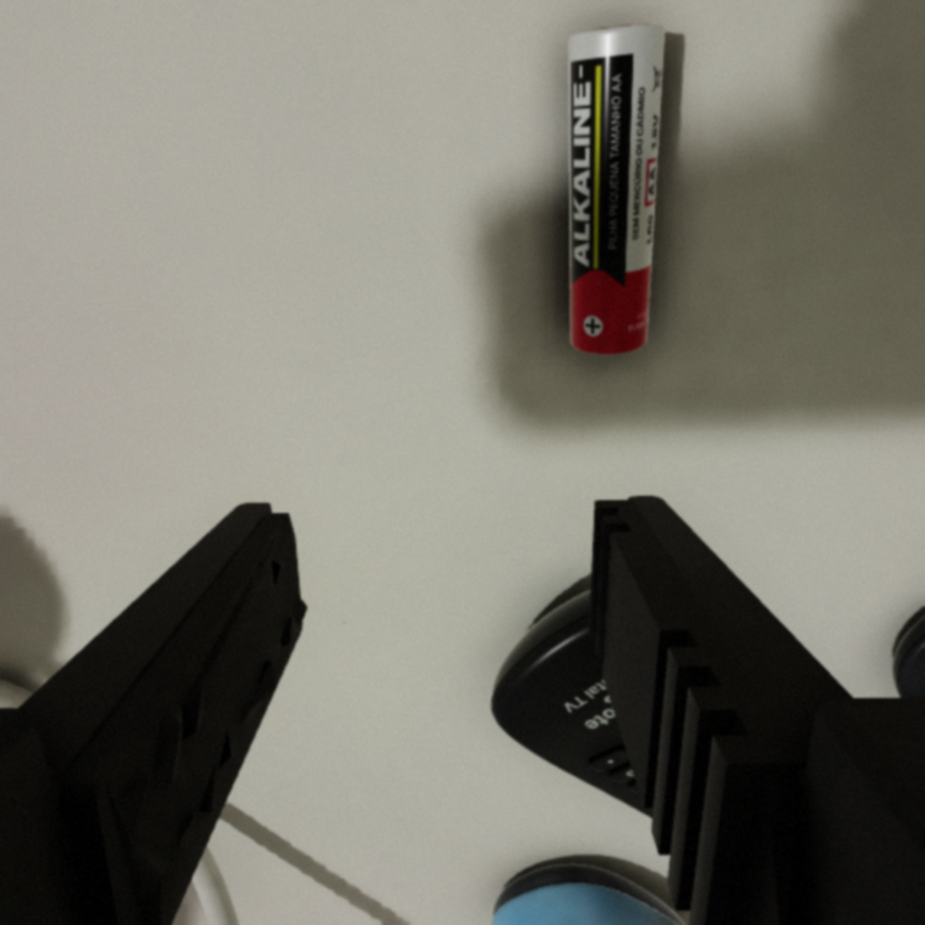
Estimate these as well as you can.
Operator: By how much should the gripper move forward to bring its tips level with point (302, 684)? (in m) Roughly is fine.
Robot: Point (302, 684): 0.08 m.
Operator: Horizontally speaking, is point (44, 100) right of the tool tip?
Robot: No.
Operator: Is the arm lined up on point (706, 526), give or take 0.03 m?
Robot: No.
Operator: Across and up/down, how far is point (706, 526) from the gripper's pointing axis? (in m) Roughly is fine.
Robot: Shift 0.06 m to the right and 0.03 m down.
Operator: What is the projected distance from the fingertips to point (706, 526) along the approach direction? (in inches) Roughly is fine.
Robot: Around 3 in to go.
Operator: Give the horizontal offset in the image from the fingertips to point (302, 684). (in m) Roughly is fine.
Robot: I'd say 0.04 m to the left.
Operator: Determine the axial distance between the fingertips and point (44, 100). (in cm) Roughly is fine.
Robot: Estimated 5 cm.
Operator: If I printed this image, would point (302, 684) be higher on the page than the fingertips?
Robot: No.
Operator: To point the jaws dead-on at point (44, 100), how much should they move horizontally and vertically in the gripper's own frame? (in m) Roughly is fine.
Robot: To line the gripper up with point (44, 100) in its own frame, it should move 0.07 m to the left and 0.06 m up.
